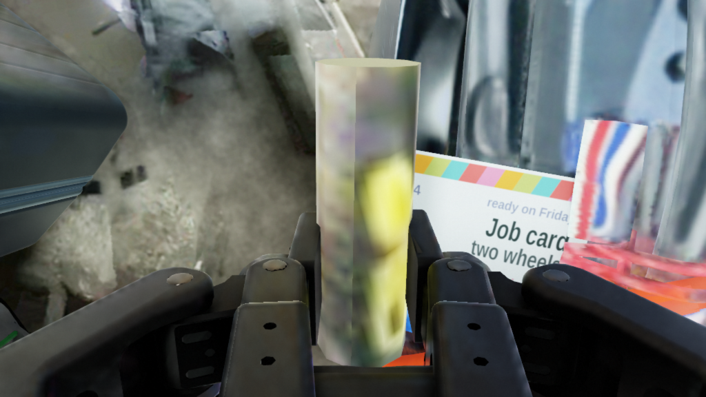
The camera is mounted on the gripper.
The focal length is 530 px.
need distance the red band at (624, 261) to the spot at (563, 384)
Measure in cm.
10.7 cm
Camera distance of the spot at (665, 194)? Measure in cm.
21.4 cm
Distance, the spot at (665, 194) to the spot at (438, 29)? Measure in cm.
12.5 cm
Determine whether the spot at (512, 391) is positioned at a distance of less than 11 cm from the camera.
yes
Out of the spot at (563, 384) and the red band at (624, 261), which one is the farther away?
the red band at (624, 261)
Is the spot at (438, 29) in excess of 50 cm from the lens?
no
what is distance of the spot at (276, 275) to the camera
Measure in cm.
10.6 cm
